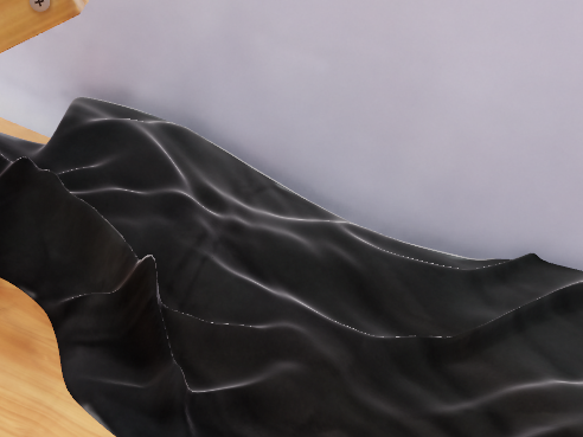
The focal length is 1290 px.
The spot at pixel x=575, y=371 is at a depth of 61.6 centimeters.
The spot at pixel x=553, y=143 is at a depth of 68.2 centimeters.
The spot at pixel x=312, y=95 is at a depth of 70.5 centimeters.
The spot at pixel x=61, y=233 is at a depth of 59.5 centimeters.
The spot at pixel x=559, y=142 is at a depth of 68.1 centimeters.
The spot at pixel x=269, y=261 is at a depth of 62.3 centimeters.
